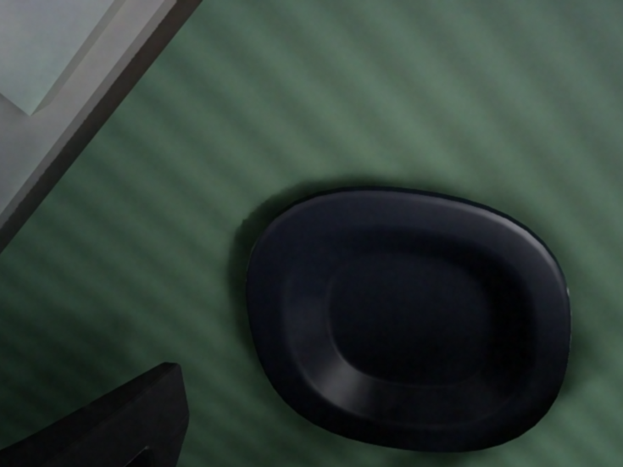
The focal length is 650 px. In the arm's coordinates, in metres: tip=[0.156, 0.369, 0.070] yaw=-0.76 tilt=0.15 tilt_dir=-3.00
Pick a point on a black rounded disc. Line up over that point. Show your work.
Black rounded disc: at (356, 274)
Spot straight below the gripper: (444, 328)
Error right in the image ≈ -0.018 m
Error up in the image ≈ 0.012 m
Image right, in the arm's axes = (cos(yaw), sin(yaw)) = (cos(-0.76), sin(-0.76)) = (0.725, -0.689)
Image up, in the arm's axes = (-sin(yaw), cos(yaw)) = (0.689, 0.725)
Move = error right × image right + error up × image up = -0.018 × (0.725, -0.689) + 0.012 × (0.689, 0.725) = (-0.005, 0.021) m
Goal = tip + move = (0.156, 0.369) + (-0.005, 0.021) = (0.151, 0.390) m
Length of the move = √((-0.005)² + 0.021²) = 0.022 m
Lined up before moving (within 0.02 m)? 0.022 ≥ 0.02, so no
